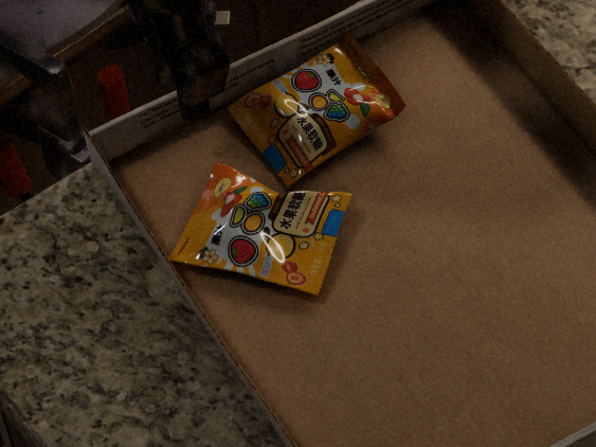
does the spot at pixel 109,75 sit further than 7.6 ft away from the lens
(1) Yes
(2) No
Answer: (2)
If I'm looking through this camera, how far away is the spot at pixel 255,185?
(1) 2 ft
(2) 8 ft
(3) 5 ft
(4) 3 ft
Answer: (3)
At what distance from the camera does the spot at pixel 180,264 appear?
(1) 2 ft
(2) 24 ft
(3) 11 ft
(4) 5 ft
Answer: (4)
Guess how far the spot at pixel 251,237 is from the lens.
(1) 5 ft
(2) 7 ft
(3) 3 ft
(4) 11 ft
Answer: (1)
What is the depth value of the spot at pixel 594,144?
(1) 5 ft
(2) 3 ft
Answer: (1)
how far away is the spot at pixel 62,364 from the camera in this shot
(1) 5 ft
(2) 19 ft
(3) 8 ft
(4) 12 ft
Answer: (1)
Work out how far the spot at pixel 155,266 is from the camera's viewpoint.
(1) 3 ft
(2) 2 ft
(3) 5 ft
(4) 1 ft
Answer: (3)
